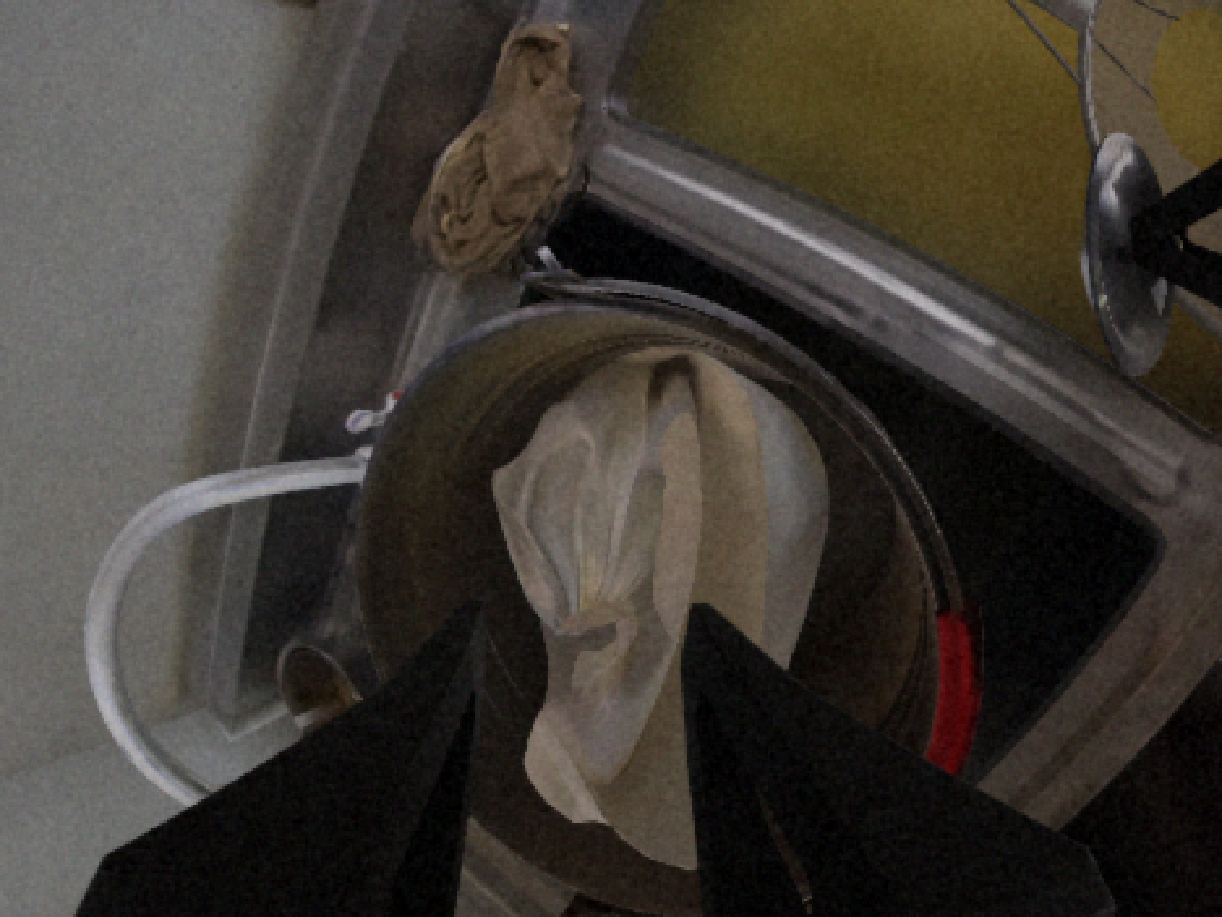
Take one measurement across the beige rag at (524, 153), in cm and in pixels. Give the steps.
Real span ≈ 16.2 cm
Opposite edges: (460, 276), (576, 56)
Apparent span = √((576 − 460)² + (276 − 56)²) = 249 px
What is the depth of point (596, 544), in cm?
30.8
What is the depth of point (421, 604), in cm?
41.3
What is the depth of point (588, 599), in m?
0.293
